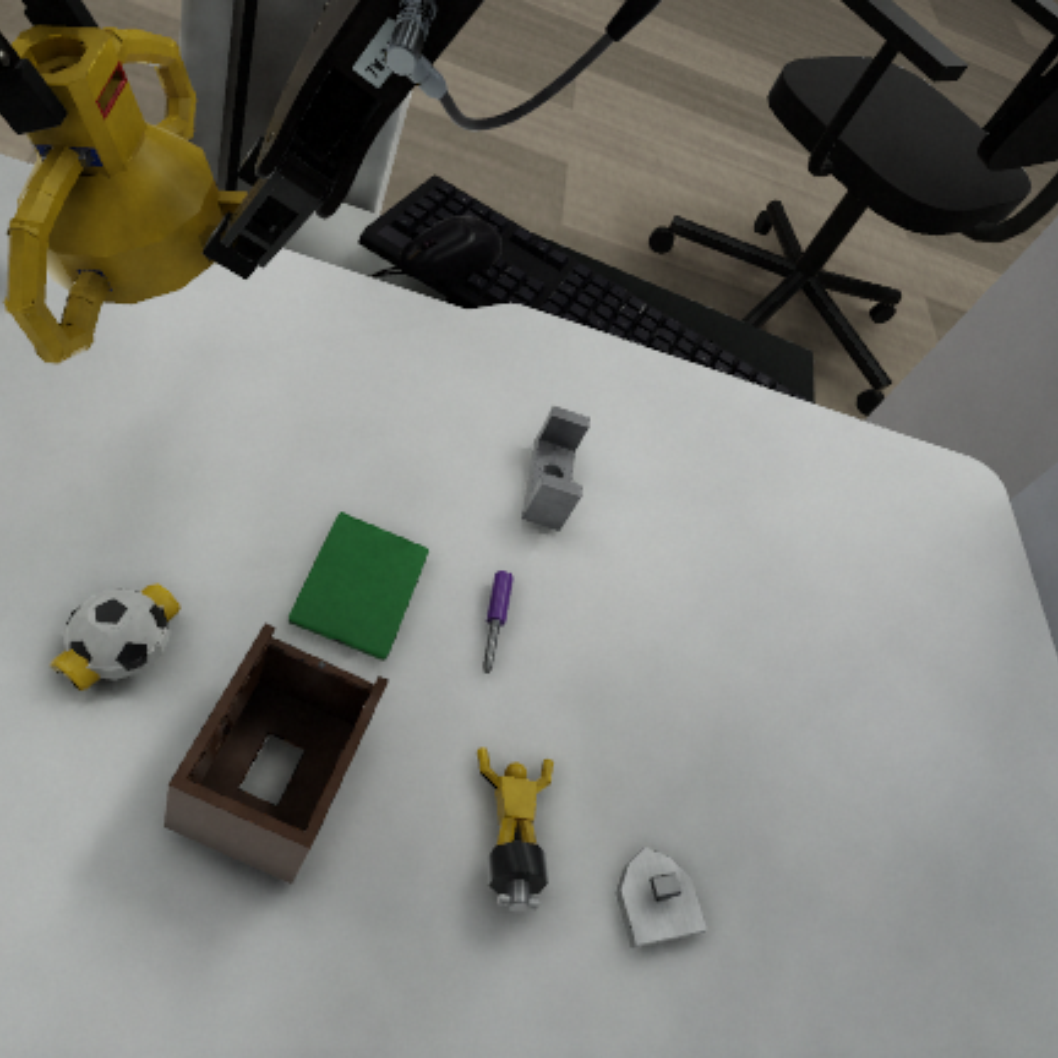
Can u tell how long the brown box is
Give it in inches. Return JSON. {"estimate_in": 3.4}
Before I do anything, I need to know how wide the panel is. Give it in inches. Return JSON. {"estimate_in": 2.1}
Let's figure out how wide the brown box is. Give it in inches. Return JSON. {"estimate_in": 2.3}
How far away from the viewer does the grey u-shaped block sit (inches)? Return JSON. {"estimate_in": 21.9}
